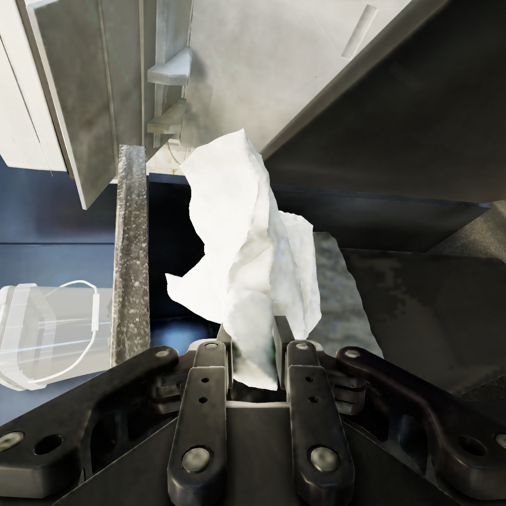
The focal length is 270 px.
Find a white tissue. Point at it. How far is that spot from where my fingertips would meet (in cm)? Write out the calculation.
Where the fingertips would meet: pixel (255, 332), depth ≈ 15.7 cm
White tissue: pixel (231, 202), depth ≈ 12.8 cm
Ahead = object depth - fingertip depth = 12.8 - 15.7 = -2.9 cm
Right of the fingertips ≈ -1.2 cm
Down from the fingertips ≈ -6.9 cm
Distance = sqrt(ahead^2 + right^2 + down^2) = sqrt((-2.9)^2 + (-1.2)^2 + (-6.9)^2) = 7.6 cm
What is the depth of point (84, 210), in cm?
100.7
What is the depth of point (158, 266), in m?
0.605
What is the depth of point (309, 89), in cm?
70.7
